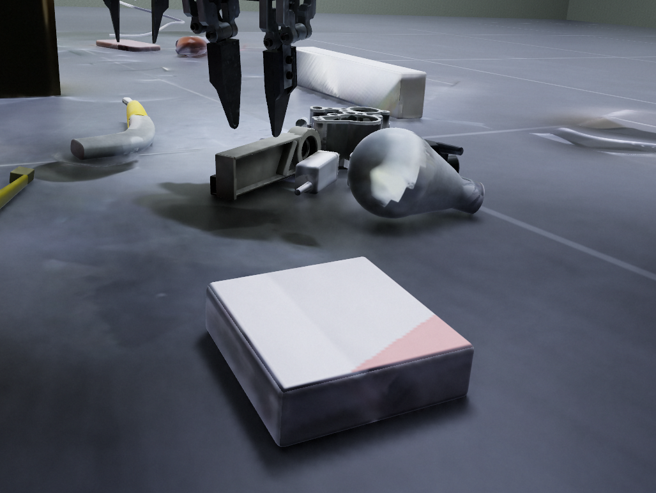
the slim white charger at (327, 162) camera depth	21 in
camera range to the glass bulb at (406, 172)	17 in
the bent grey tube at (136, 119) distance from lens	25 in
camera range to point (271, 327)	11 in
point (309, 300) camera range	12 in
